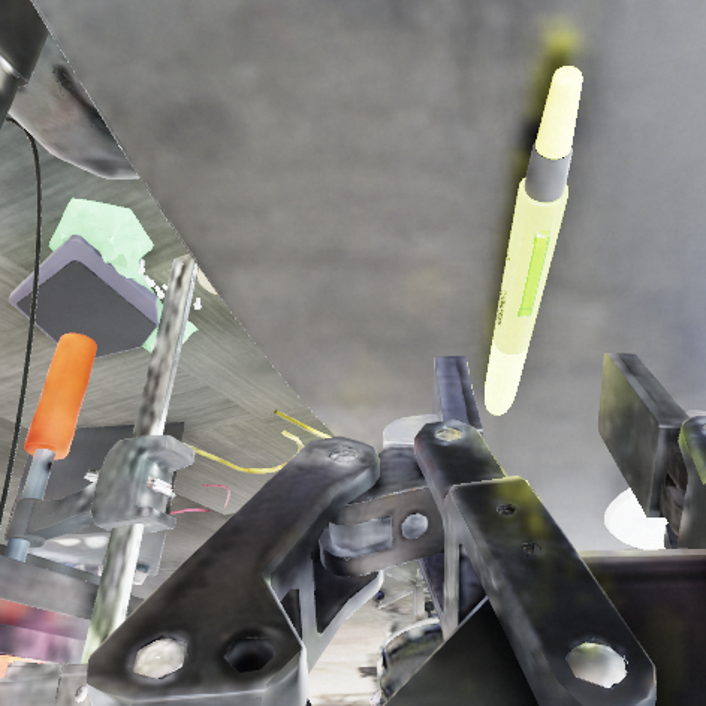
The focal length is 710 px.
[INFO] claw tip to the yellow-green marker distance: 4.4 centimetres.
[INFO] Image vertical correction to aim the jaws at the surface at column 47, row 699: Down.
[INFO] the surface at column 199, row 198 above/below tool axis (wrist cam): Up by 4.0 centimetres.
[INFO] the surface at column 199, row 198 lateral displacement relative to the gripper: Left by 8.6 centimetres.
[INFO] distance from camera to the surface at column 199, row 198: 19.2 centimetres.
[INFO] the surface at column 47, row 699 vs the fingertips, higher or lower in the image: Lower.
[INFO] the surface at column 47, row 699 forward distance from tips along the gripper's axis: 7.2 centimetres.
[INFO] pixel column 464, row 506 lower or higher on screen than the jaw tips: Lower.
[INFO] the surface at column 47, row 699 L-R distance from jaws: Left by 18.3 centimetres.
